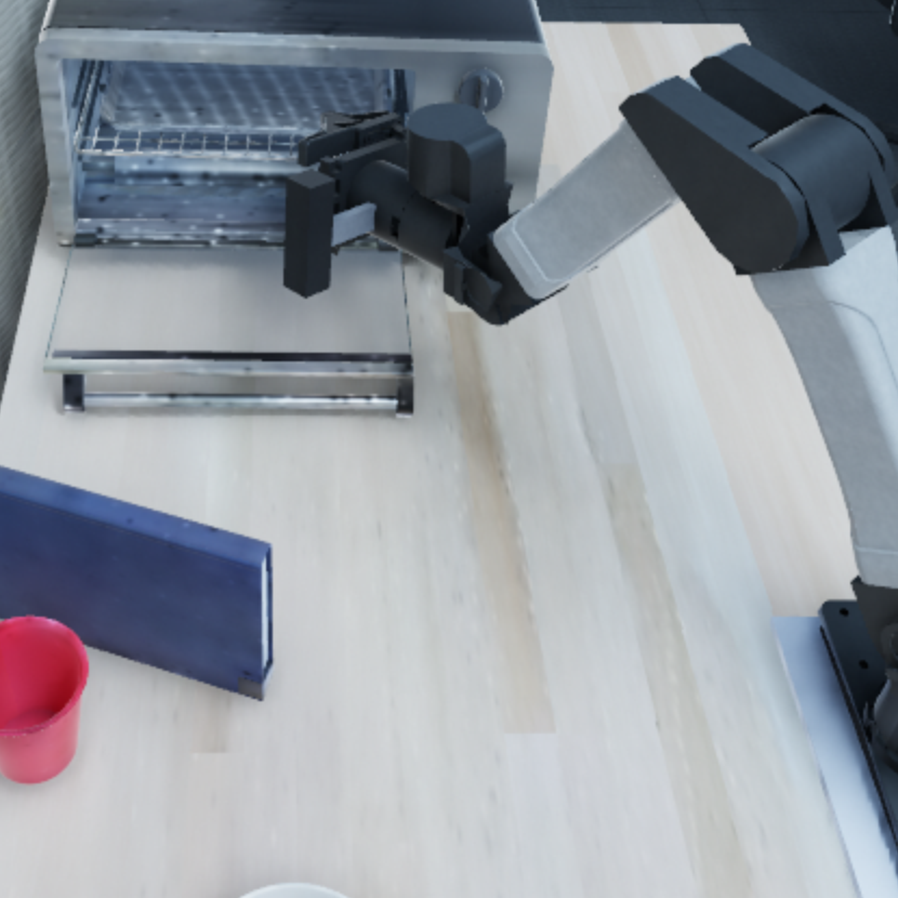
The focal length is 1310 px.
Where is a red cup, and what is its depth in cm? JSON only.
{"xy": [29, 743], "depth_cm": 74.8}
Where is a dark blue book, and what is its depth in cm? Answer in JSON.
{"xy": [163, 600], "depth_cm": 80.4}
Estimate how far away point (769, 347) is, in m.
1.109
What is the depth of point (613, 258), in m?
1.194
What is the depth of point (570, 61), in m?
1.457
